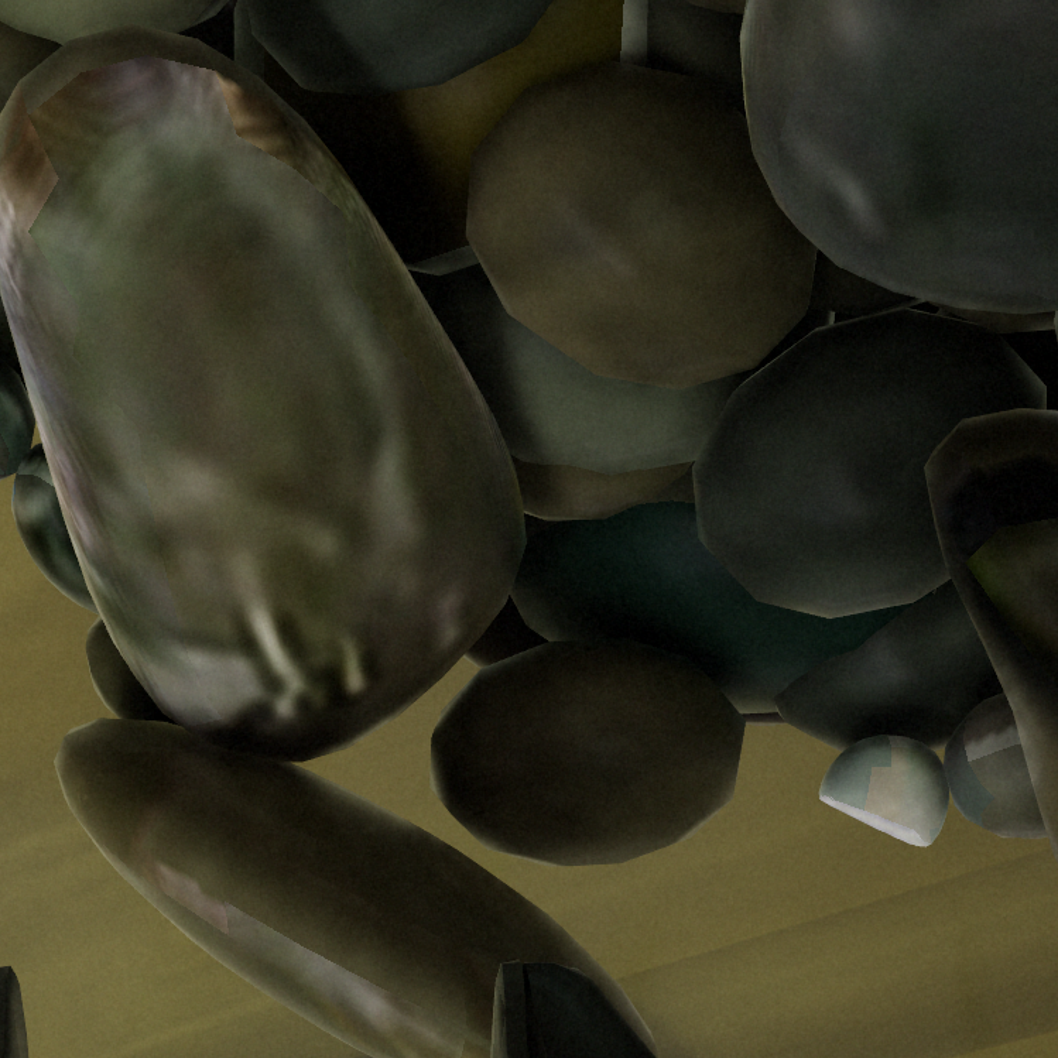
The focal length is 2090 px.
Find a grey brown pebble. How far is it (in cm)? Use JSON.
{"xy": [215, 294], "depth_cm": 15.4}
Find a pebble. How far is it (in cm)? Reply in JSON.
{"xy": [904, 781], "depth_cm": 19.6}
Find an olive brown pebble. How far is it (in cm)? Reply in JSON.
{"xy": [391, 887], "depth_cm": 17.2}
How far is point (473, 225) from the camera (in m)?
0.171
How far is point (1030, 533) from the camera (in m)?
0.140
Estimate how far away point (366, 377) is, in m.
0.165
